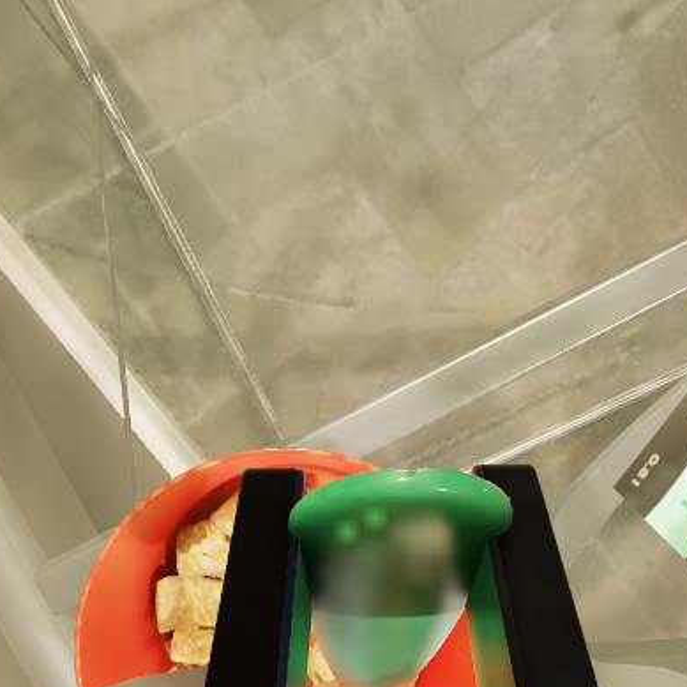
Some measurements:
Of the cereal square at 211,557 and the green spoon at 424,539, is the latter farther from the camera?
no
Of the spot at pixel 488,560 and the spot at pixel 166,634, is the latter farther from the camera?
yes
Of the spot at pixel 189,541 and the spot at pixel 550,626, is the latter farther from the camera?
no
What depth does the camera see the spot at pixel 362,574 at in inches?
3.5
What is the depth value of the spot at pixel 493,675 in inches?
3.2
